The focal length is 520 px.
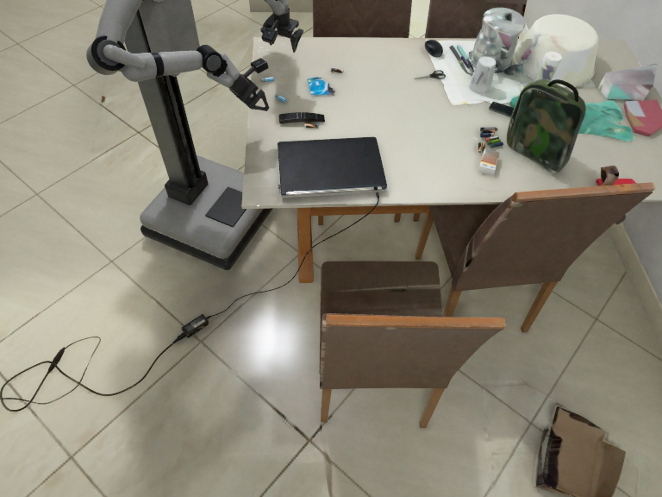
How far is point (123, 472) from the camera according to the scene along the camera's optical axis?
1.947 meters

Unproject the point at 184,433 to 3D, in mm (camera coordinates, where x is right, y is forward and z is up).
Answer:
(-566, 2033, -713)

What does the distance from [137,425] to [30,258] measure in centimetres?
101.8

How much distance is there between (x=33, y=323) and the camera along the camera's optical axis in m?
2.290

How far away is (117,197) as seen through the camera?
2719mm

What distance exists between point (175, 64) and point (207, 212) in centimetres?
102.7

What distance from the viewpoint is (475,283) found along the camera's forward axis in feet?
6.363

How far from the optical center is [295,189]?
166.2cm

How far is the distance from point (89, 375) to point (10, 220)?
0.993 meters

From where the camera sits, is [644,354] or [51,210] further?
[51,210]

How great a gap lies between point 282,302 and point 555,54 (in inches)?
58.68

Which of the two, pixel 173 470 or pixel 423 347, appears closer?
pixel 423 347

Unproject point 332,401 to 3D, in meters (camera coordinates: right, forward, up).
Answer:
(0.006, 2.118, -0.618)

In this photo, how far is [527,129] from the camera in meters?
1.743

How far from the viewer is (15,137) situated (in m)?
2.951

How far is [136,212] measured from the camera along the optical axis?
8.735 ft

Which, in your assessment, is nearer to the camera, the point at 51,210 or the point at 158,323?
the point at 158,323
